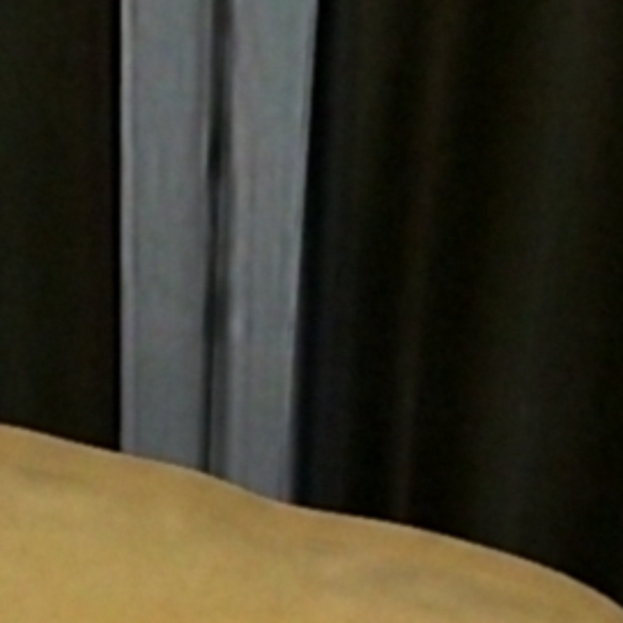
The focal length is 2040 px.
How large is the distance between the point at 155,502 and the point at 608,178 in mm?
163

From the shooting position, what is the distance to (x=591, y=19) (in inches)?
17.55

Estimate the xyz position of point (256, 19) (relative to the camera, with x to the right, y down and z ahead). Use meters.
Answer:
(-0.012, -0.063, 0.441)

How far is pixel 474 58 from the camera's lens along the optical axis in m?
0.452

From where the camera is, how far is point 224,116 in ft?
1.487

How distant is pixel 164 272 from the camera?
0.474 metres

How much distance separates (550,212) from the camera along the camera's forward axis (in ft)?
1.543

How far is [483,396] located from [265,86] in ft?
0.327

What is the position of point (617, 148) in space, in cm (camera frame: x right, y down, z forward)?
(7.0, -3.7, 46.2)

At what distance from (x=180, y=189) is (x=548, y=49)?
0.290 ft

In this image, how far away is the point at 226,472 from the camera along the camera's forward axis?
0.502m

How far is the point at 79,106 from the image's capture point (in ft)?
1.535

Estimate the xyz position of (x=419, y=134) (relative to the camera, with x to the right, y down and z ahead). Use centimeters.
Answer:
(2.5, -4.0, 46.2)

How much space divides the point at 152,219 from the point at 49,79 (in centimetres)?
3.9

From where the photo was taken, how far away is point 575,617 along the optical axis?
0.352 metres

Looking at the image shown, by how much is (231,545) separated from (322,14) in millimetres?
149

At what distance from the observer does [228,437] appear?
49.7 cm
